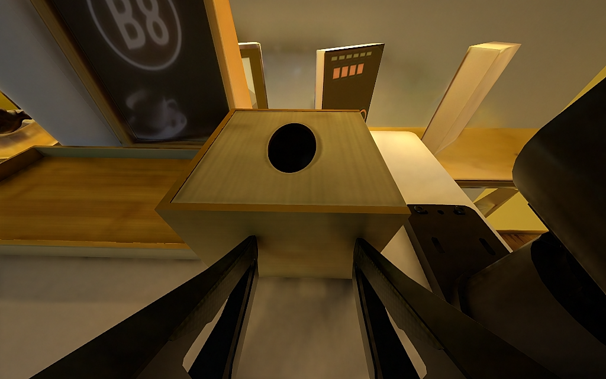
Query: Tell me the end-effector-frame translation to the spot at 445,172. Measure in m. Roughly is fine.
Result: 0.18 to the right; 0.02 down; 0.15 forward
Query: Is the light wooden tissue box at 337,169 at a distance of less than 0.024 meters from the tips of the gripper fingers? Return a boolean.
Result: false
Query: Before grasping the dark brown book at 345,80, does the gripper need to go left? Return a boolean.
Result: false
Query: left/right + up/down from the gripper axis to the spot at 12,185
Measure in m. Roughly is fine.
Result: 0.33 to the left; 0.02 down
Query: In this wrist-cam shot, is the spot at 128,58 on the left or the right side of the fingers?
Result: left
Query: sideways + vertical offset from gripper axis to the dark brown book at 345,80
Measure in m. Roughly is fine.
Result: 0.08 to the right; 0.09 up
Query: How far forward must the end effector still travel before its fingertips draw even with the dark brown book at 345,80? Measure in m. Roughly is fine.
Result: 0.35
